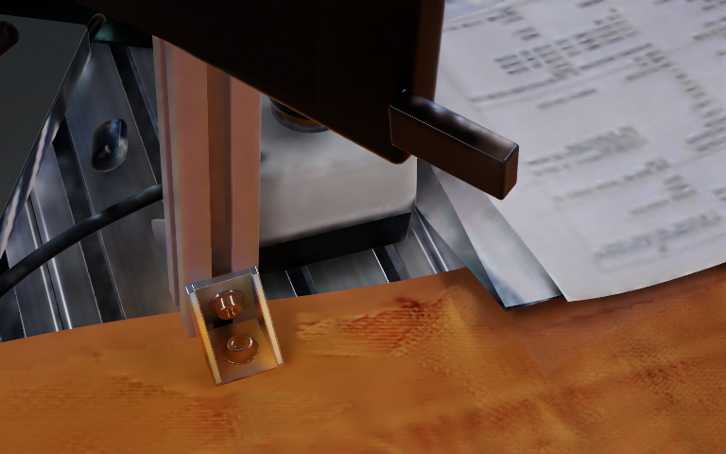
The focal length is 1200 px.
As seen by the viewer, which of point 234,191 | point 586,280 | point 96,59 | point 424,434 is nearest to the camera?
point 234,191

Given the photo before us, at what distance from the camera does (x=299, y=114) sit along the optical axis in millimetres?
477

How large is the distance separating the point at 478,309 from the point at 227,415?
0.379 feet

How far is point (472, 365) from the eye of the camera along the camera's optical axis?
19.10 inches

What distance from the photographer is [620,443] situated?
18.31 inches

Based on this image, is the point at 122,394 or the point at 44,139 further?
the point at 44,139

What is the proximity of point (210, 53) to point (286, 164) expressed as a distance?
0.524 feet

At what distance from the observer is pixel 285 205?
1.589ft

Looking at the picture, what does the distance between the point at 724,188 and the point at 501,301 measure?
13.0 cm

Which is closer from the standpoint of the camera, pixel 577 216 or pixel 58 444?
pixel 58 444

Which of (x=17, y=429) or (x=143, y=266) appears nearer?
(x=17, y=429)

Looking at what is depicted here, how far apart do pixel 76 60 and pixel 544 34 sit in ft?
0.78

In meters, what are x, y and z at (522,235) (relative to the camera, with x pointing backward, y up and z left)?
(-0.499, -0.004, -0.066)

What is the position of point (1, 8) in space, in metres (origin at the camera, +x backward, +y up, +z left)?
(-0.618, 0.112, 0.185)

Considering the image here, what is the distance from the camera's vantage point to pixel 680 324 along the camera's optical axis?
506 millimetres

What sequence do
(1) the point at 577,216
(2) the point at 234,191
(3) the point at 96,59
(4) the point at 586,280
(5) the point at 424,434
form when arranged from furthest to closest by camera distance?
(3) the point at 96,59 → (1) the point at 577,216 → (4) the point at 586,280 → (5) the point at 424,434 → (2) the point at 234,191

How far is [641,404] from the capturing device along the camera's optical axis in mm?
478

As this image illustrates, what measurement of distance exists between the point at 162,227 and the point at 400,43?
22.9 cm

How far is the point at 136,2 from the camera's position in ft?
1.02

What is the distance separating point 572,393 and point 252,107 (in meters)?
0.18

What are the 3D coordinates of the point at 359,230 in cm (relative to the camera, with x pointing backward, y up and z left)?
(-51.2, -0.1, 0.1)

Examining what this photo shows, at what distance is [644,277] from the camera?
0.51 meters

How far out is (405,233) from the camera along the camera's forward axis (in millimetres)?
525
